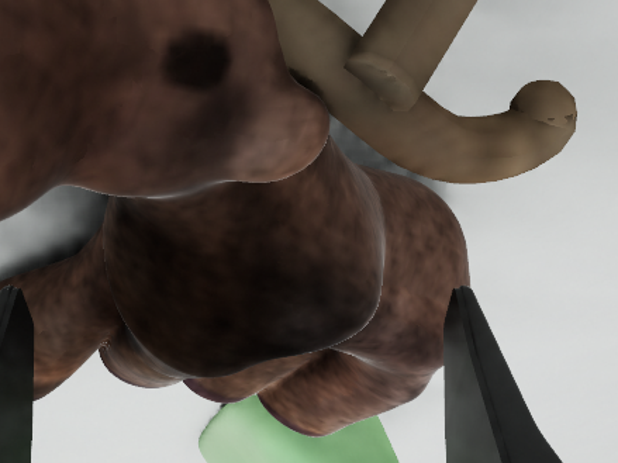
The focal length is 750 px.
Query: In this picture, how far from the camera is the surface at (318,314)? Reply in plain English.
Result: Roughly 148 millimeters from the viewpoint.
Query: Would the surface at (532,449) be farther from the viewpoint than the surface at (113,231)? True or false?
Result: false
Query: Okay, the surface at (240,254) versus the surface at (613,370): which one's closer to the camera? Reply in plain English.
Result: The surface at (240,254), I think.
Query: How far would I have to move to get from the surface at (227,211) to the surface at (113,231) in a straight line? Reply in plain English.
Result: They're about 40 millimeters apart.
